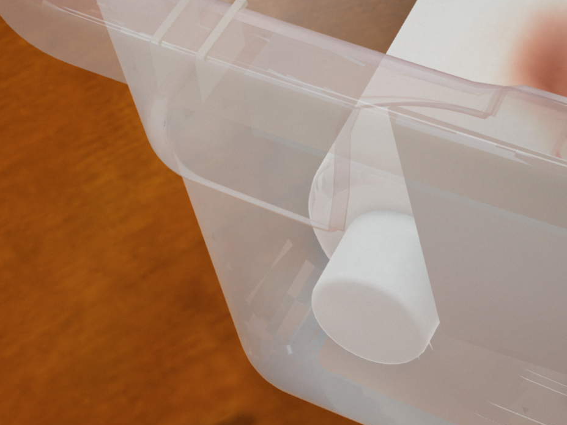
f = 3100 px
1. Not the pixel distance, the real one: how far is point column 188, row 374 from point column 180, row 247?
3.5 centimeters
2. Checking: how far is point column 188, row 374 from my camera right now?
64.7 centimeters
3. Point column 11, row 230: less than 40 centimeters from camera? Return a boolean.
false
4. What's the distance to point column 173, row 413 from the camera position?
64.2 centimeters
